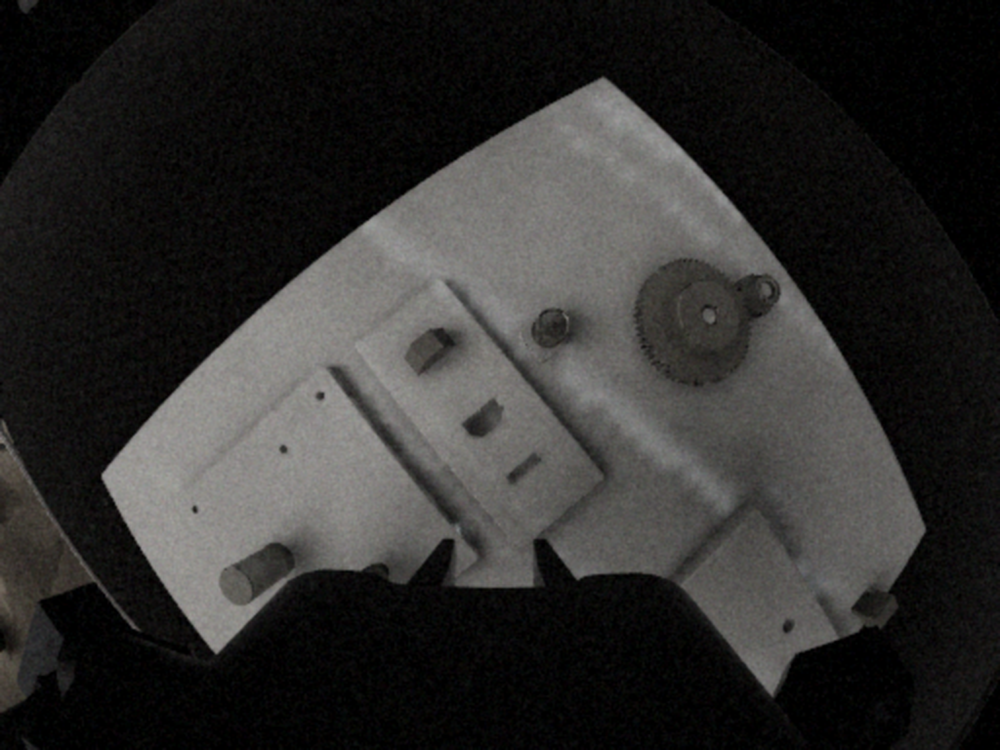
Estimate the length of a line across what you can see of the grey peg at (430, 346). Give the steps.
Physical size ~ 2.1 cm
Opposite edges: (408, 364), (447, 334)
Apparent size = sqrt((447 - 408)**2 + (364 - 334)**2) = 49 px
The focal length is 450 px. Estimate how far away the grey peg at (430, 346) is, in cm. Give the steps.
Depth = focal length * physical size / apparent size = 450 * 2.1 / 49 = 19.3 cm
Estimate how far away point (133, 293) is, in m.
0.20
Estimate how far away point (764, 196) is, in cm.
23.3
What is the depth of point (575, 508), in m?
0.20
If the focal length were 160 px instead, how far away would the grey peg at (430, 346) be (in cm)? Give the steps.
Depth = focal length * physical size / apparent size = 160 * 2.1 / 49 = 6.9 cm
